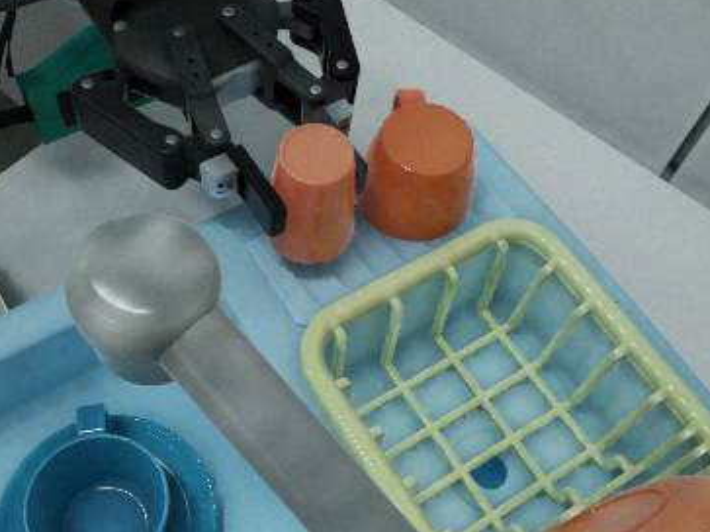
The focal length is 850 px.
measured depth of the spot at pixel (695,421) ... 14.6 inches
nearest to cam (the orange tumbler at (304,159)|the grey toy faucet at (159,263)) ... The grey toy faucet
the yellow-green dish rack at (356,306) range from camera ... 14.9 inches
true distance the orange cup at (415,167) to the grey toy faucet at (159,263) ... 8.7 inches
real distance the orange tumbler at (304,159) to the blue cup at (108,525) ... 7.4 inches
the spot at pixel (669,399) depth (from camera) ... 14.8 inches
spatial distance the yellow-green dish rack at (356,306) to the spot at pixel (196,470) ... 4.2 inches
